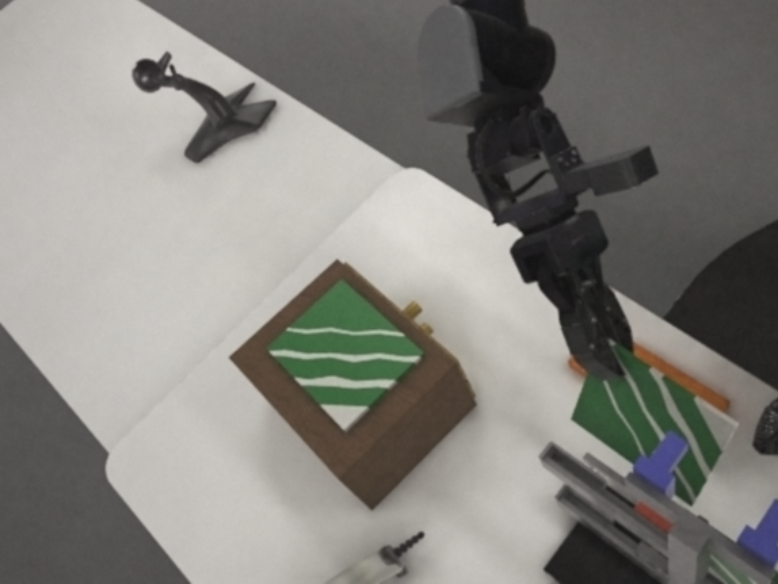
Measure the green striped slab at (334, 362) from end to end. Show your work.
True size ≈ 12.0 cm
Endpoints: (306, 390), (383, 316)
Apparent size = √((383 − 306)² + (390 − 316)²) = 107 px
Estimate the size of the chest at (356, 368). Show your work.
True size ≈ 24.6 cm
Endpoints: (293, 298), (431, 451)
Apparent size = √((431 − 293)² + (451 − 298)²) = 206 px
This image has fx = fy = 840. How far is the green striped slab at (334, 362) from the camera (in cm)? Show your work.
Depth = focal length × true size / apparent size = 840 × 12.0 / 107 = 94.2 cm
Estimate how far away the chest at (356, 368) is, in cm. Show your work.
Depth = focal length × true size / apparent size = 840 × 24.6 / 206 = 100.3 cm
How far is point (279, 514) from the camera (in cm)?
100.3
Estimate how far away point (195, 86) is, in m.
1.38
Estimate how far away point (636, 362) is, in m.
0.81
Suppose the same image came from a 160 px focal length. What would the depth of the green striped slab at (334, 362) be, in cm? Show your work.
Depth = focal length × true size / apparent size = 160 × 12.0 / 107 = 17.9 cm
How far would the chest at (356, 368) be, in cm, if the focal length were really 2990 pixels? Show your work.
Depth = focal length × true size / apparent size = 2990 × 24.6 / 206 = 357.1 cm
